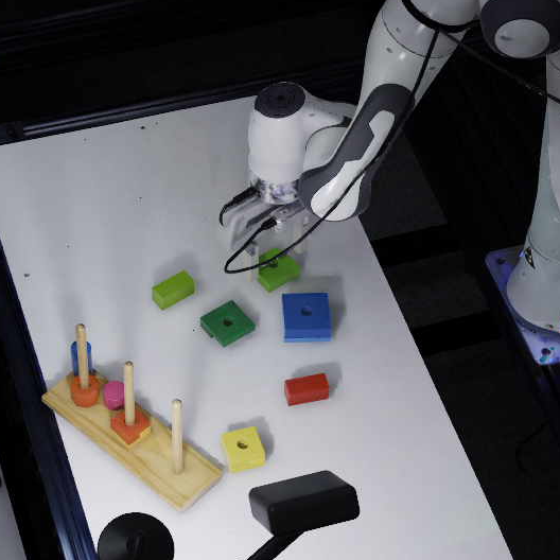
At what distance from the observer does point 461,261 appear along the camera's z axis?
14.248 ft

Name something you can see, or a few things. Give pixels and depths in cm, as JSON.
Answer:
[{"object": "red block", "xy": [309, 383], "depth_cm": 286.9}, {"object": "yellow block", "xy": [230, 438], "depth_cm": 280.1}, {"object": "wooden stand", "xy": [173, 484], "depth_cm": 276.2}, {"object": "orange octagonal block", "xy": [81, 396], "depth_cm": 281.5}, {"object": "dark green square block", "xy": [228, 334], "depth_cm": 292.8}, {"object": "blue square block", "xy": [293, 305], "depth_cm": 295.3}]

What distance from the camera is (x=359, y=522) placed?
2760 mm

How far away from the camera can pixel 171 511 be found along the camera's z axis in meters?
2.758

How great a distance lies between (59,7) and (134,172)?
0.411 metres

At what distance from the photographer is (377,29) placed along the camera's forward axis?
258.2 cm

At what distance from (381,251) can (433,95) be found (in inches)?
35.41

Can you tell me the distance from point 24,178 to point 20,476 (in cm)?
56.4

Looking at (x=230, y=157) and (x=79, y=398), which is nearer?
(x=79, y=398)

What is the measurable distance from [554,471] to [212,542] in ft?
4.709

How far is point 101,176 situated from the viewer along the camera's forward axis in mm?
3138

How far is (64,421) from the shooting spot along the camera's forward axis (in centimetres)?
284.4

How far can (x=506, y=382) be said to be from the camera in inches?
163.16

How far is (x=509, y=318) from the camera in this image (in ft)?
9.852

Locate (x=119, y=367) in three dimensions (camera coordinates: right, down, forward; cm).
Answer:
(-23.6, 12.8, 290.8)

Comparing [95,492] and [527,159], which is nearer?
[95,492]

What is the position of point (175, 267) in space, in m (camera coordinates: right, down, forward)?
(-0.160, -0.019, 3.029)

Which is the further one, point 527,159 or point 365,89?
point 527,159
